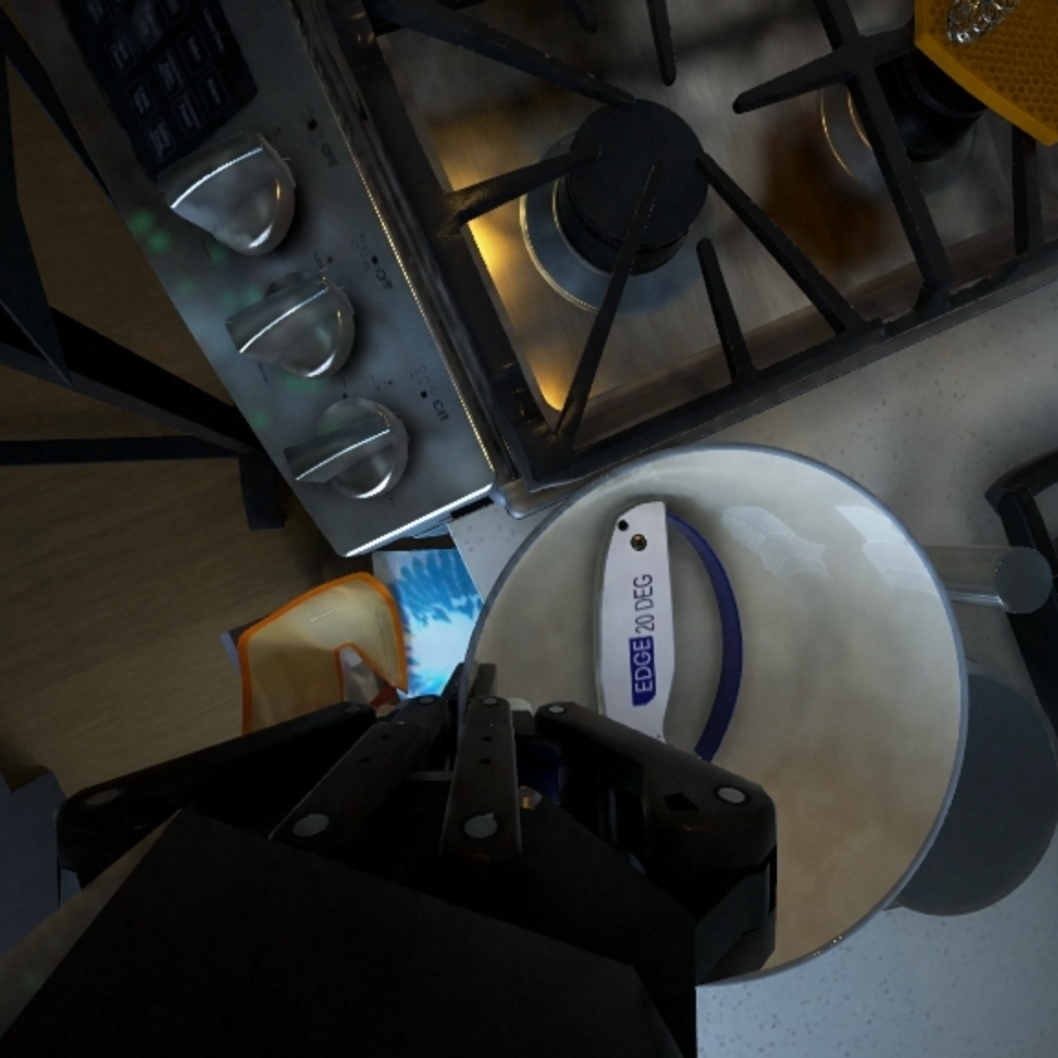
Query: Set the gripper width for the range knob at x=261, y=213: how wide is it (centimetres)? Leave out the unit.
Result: 5.3
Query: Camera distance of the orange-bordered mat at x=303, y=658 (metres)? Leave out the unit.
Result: 0.871
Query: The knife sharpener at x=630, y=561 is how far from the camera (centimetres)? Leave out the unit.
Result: 19.1
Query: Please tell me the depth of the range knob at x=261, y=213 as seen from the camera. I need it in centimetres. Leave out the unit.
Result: 21.9
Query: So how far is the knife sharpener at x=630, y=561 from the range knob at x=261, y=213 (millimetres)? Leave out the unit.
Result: 244
